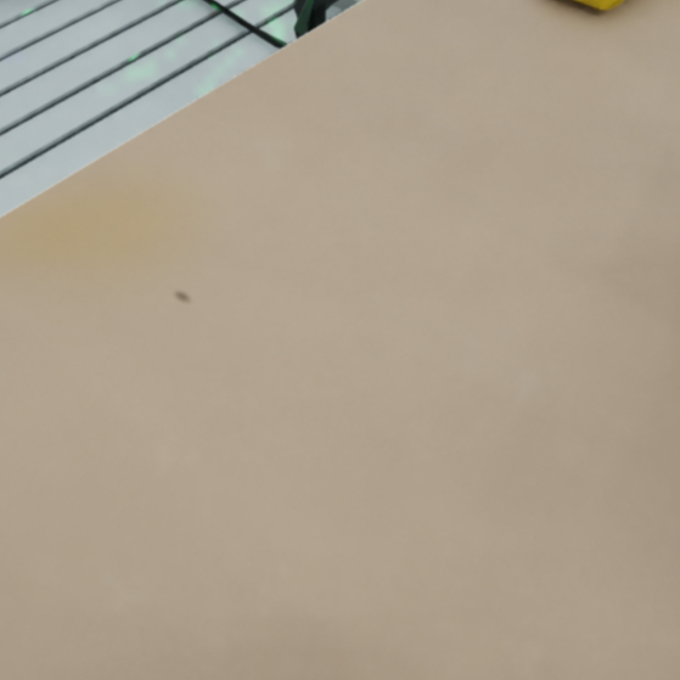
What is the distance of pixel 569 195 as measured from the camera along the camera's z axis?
0.189 metres

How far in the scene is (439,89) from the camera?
219mm

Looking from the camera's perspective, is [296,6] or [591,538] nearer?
[591,538]

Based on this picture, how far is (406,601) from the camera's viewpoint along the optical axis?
12.6 centimetres

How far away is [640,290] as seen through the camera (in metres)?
0.168

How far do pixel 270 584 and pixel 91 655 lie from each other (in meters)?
0.029

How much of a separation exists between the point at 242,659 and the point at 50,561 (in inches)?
1.49

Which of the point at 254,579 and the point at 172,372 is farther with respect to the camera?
the point at 172,372

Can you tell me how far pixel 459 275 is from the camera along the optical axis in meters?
0.173

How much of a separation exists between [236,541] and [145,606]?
18 mm

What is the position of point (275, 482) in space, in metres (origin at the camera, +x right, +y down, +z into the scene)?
(-0.011, 0.025, 0.143)

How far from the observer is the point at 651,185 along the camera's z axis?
189mm

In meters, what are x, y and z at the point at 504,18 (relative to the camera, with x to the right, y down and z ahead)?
(0.048, -0.092, 0.240)

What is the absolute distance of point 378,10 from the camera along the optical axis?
0.246 m

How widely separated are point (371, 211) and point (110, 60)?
35.7 cm

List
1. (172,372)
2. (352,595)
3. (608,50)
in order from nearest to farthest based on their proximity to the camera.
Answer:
(352,595)
(172,372)
(608,50)

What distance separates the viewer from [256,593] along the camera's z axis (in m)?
0.129

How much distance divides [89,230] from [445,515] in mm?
106

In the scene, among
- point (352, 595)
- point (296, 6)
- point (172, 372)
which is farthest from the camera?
point (296, 6)

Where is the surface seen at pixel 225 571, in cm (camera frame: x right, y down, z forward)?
(-1.9, 3.8, 13.2)

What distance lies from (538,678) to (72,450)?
0.091m

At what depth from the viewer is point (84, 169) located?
0.669 feet

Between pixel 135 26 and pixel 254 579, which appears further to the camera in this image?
pixel 135 26
